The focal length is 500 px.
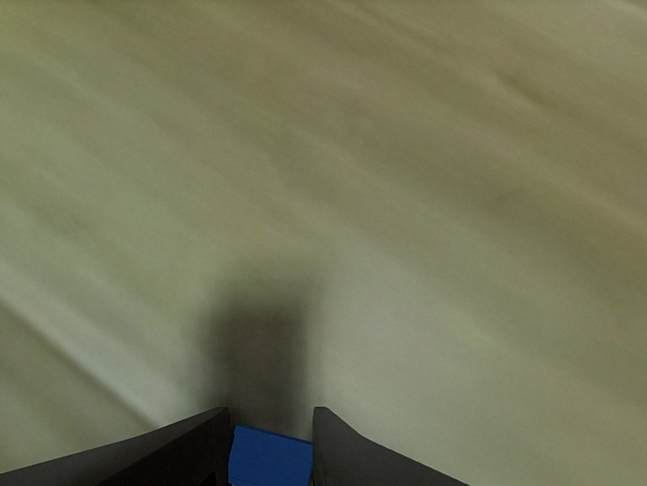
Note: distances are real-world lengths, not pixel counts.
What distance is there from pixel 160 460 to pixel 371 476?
0.098 feet

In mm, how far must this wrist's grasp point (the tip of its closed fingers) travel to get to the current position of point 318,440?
40

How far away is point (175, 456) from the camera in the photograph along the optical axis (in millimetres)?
72

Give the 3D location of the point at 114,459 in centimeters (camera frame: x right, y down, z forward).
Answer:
(-2.5, 2.6, 6.0)

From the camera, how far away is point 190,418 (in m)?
0.091

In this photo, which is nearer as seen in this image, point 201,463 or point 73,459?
point 73,459

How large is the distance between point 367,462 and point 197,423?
0.038 metres

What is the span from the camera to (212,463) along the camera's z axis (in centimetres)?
9.1

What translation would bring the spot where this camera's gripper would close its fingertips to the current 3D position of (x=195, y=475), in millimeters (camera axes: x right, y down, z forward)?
(-10, -4, -27)

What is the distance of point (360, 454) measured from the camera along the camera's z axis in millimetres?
63

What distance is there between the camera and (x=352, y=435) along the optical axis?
7.5cm

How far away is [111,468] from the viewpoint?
5.6cm

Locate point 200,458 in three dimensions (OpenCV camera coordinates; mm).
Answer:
(-21, 36, 83)

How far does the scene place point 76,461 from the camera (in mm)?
59

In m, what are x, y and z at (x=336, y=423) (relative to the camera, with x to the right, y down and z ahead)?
(0.002, 0.031, 0.085)

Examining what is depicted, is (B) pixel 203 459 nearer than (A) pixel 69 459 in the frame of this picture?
No

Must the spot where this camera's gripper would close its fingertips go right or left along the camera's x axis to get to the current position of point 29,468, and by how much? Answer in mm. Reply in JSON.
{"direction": "left", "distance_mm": 22}

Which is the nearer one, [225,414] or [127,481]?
[127,481]

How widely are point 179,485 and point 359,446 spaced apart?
28 millimetres

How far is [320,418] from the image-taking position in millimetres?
90

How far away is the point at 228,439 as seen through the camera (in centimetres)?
10.6

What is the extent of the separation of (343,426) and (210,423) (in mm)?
25
